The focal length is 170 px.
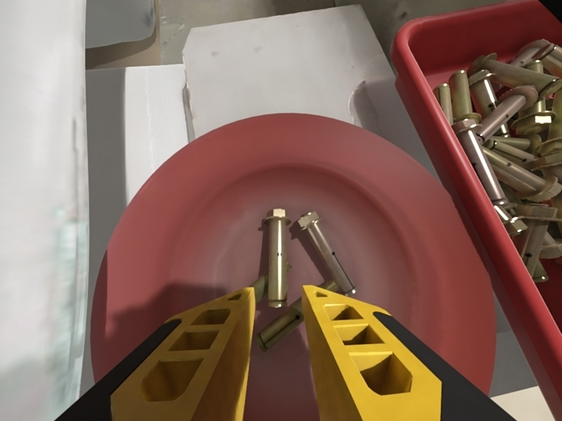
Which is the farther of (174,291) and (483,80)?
(483,80)

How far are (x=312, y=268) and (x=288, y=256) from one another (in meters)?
0.018

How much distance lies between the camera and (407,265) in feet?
0.344

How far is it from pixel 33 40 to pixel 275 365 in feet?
0.678

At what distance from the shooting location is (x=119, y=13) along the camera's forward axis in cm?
25.1

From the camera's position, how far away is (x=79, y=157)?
80 millimetres

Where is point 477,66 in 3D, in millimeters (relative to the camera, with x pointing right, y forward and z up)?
(166, 145, 122)

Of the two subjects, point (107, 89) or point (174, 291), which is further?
point (107, 89)

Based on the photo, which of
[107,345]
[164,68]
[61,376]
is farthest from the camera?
[164,68]

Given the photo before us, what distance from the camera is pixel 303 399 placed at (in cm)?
9.6

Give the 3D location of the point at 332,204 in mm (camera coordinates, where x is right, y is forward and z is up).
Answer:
(38, 126, 5)

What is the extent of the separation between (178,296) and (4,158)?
0.089m

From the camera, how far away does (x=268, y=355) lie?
0.355 ft

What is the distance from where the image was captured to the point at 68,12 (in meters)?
0.090

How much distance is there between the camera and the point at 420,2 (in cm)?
18.4

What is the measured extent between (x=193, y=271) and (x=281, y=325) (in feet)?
0.214

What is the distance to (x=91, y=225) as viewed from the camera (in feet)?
0.517

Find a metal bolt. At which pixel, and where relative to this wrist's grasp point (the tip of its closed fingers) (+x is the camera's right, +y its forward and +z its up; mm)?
[277,233], offset (0, 20, 29)
